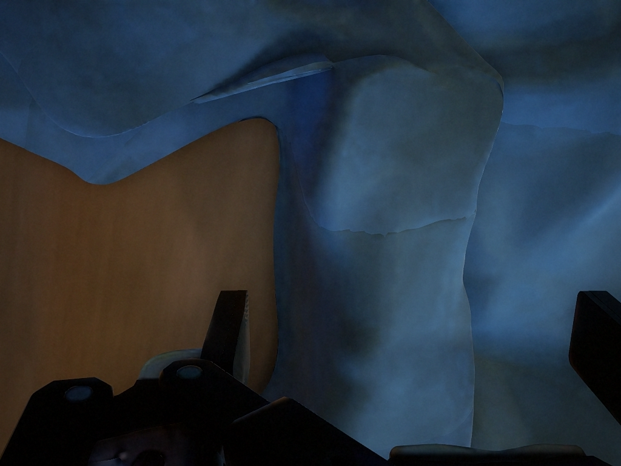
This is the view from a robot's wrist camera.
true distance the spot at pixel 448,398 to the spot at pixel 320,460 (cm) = 7.7
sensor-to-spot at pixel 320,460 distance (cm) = 8.3
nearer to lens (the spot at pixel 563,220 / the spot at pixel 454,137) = spot at pixel 454,137
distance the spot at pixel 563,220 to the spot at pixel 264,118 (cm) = 9.0
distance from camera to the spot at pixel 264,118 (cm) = 18.3
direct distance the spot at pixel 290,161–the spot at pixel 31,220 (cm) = 9.0
